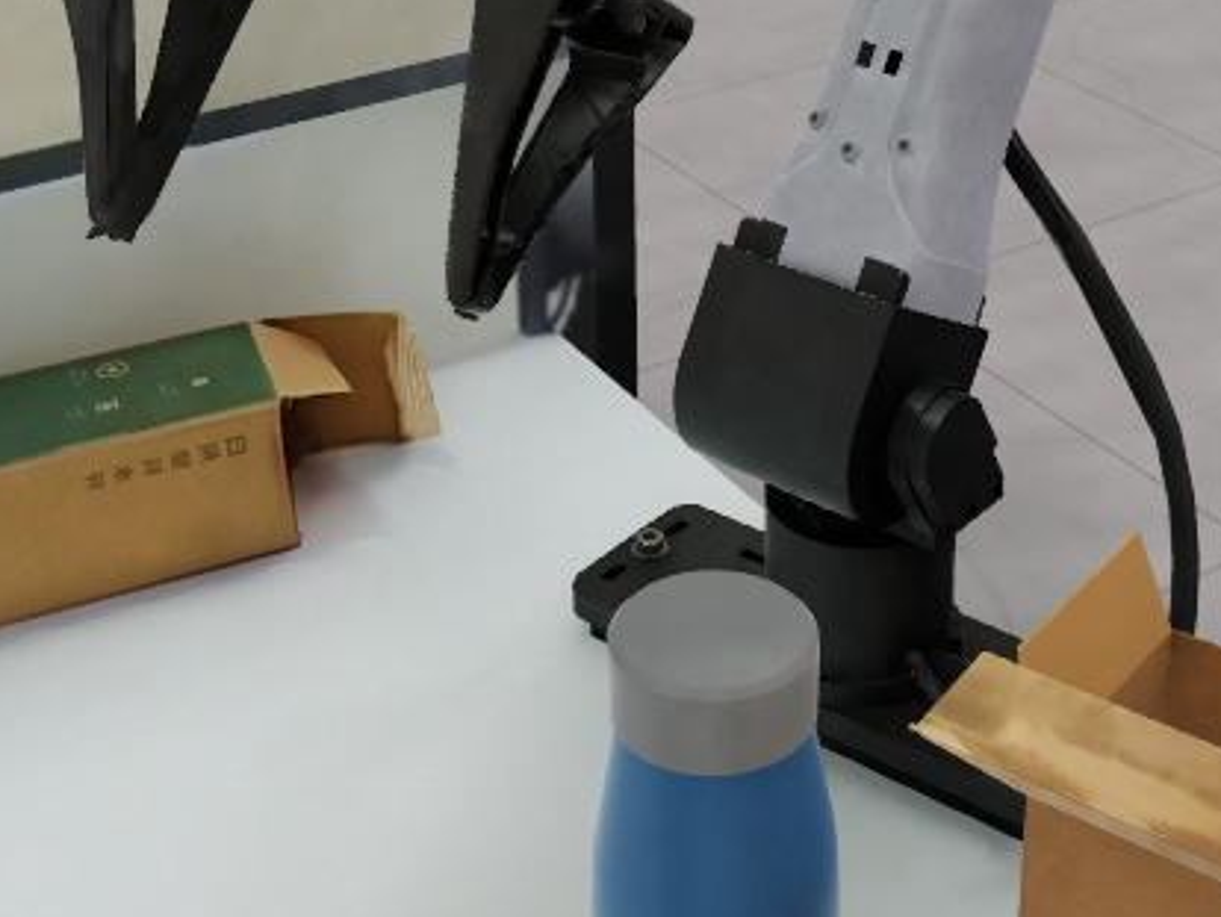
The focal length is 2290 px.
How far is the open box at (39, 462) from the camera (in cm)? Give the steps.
Real span ~ 8.6 cm
Opposite edges: (17, 372), (76, 606)
Span in the image = sqrt((76 - 17)**2 + (606 - 372)**2) = 241 px
Distance = focal length * real span / span in the image = 2290 * 8.6 / 241 = 81.7 cm
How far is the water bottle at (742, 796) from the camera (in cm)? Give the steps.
Real span ~ 4.8 cm
Opposite edges: (599, 796), (828, 796)
Span in the image = 828 - 599 = 229 px
Distance = focal length * real span / span in the image = 2290 * 4.8 / 229 = 48.0 cm
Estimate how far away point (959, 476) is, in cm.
68.5
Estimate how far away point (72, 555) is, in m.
0.800
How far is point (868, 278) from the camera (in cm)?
67.3
